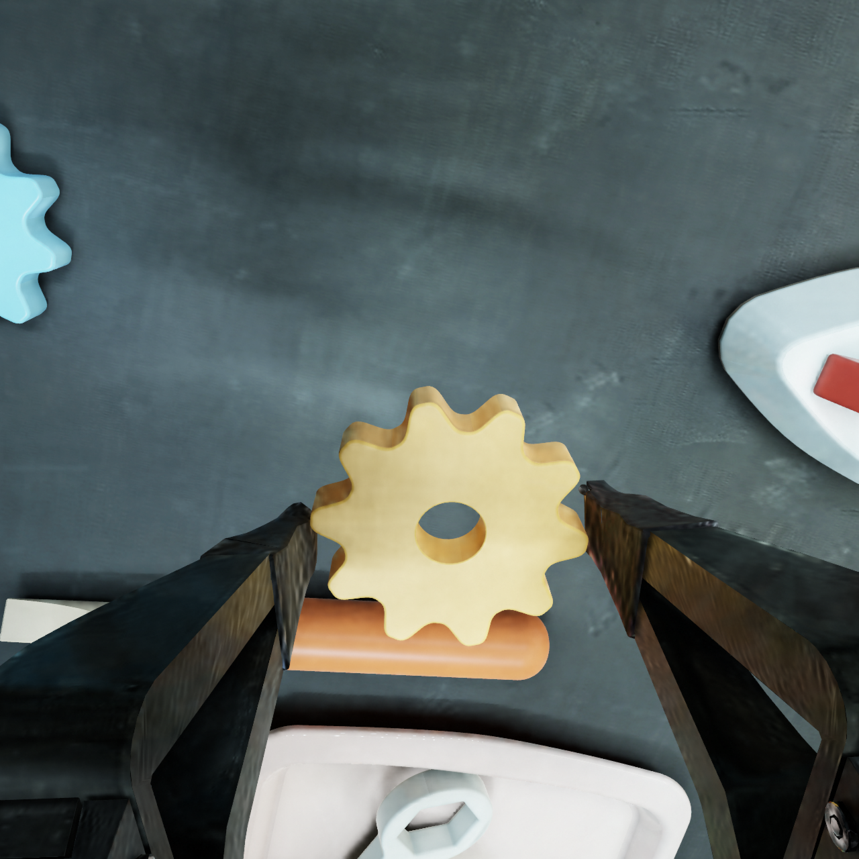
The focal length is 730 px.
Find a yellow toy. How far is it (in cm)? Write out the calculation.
Location: (504, 556)
Endpoints: (329, 572), (571, 457)
Span in pixels = sqrt((571 - 329)^2 + (572 - 457)^2) = 268 px
Actual span: about 5.2 cm
Distance from the camera = focal length * actual span / span in pixels = 730 * 5.2 / 268 = 14.2 cm
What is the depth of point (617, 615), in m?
0.227
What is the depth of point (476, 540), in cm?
14.7
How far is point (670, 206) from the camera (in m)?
0.182
